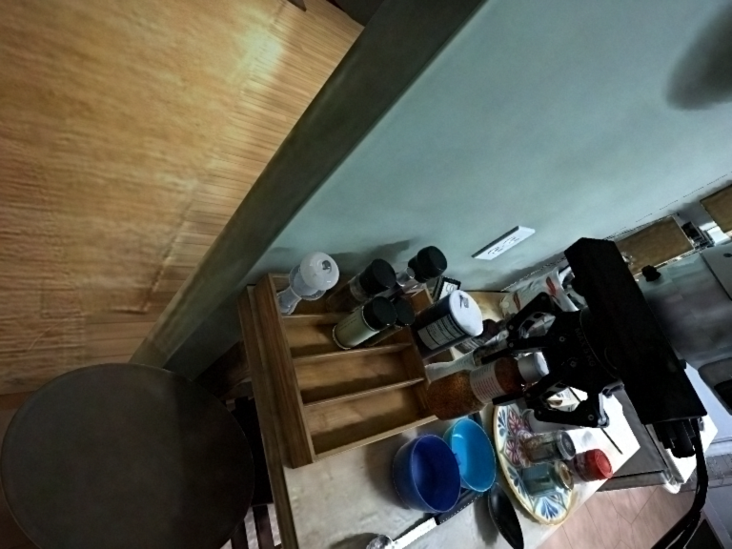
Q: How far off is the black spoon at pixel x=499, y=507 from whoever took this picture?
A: approx. 701 millimeters
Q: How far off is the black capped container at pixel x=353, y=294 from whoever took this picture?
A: approx. 615 millimeters
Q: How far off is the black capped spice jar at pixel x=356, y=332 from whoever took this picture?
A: approx. 603 millimeters
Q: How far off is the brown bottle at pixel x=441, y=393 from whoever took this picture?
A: approx. 467 millimeters
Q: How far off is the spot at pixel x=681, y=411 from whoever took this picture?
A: approx. 245 millimeters
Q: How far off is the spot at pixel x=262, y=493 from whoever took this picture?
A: approx. 811 millimeters
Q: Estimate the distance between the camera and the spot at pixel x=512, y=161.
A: approx. 514 millimeters
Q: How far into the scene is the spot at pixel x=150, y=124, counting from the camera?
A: approx. 1781 millimeters
